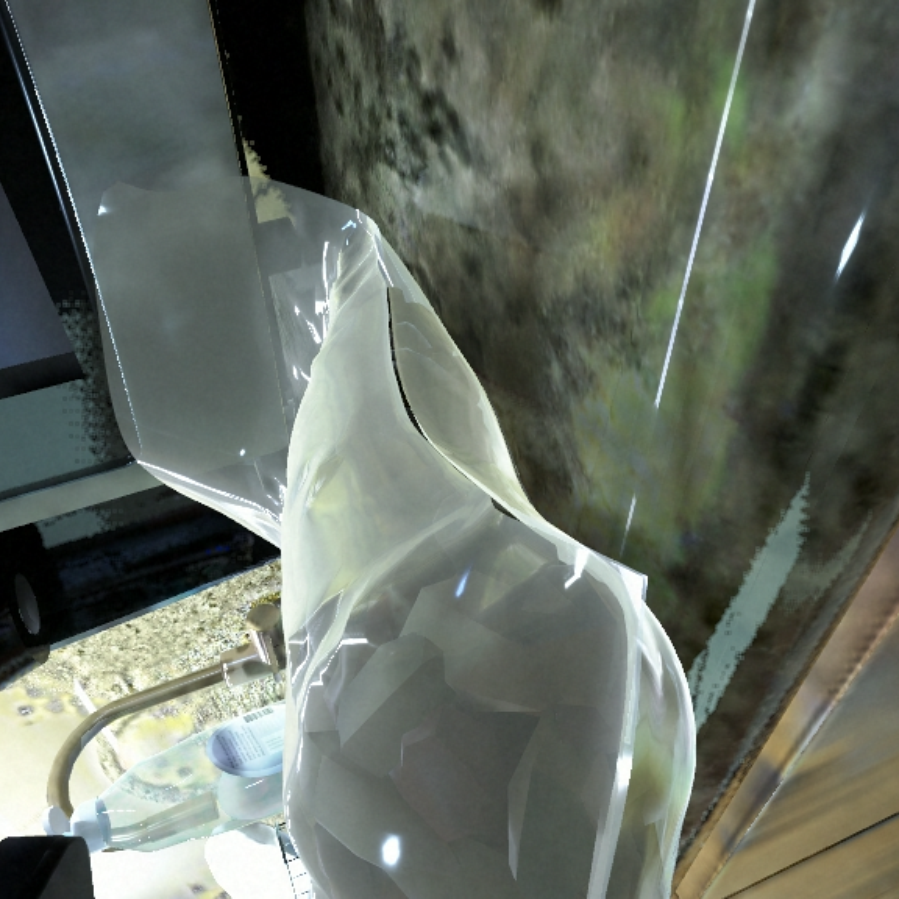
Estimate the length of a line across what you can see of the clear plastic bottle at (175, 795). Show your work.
Real span ~ 6.9 cm
Opposite edges: (159, 752), (193, 839)
Span in pixels = sqrt((193 - 159)**2 + (839 - 752)**2) = 93 px
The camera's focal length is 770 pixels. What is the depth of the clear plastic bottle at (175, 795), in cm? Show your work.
Depth = focal length * real span / span in pixels = 770 * 6.9 / 93 = 57.1 cm
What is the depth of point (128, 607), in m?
0.536
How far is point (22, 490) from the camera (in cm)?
27.2
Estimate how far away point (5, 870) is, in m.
0.070
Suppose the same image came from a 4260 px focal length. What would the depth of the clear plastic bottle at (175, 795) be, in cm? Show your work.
Depth = focal length * real span / span in pixels = 4260 * 6.9 / 93 = 316.1 cm
